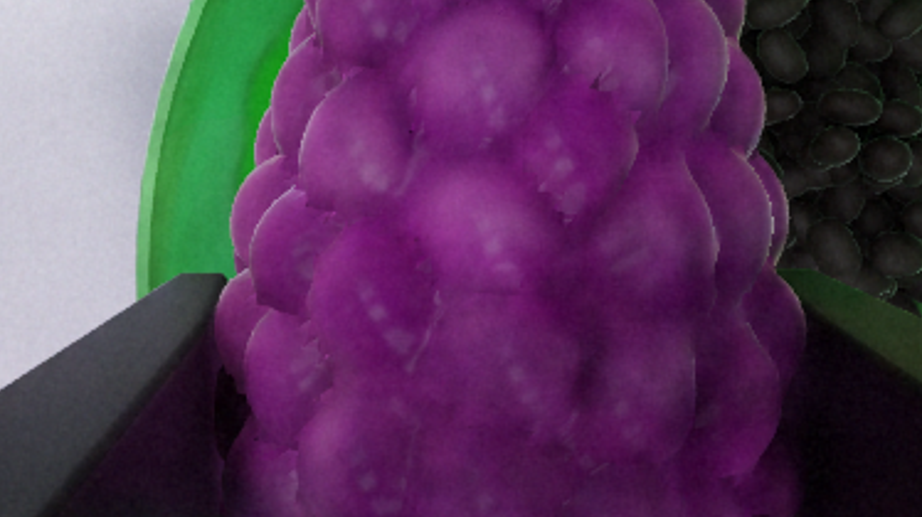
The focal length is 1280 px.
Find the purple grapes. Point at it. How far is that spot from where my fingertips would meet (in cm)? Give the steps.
Where the fingertips would meet: pixel (468, 329), depth ~ 11.2 cm
Purple grapes: pixel (523, 52), depth ~ 8.4 cm
Ahead = object depth - fingertip depth = 8.4 - 11.2 = -2.8 cm
Right of the fingertips ~ 0.2 cm
Down from the fingertips ~ -2.1 cm
Straight-line distance = sqrt(ahead**2 + right**2 + down**2) = sqrt((-2.8)**2 + 0.2**2 + (-2.1)**2) = 3.5 cm
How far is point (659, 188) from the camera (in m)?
0.085
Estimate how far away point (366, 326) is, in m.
0.084
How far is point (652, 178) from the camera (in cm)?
8.5
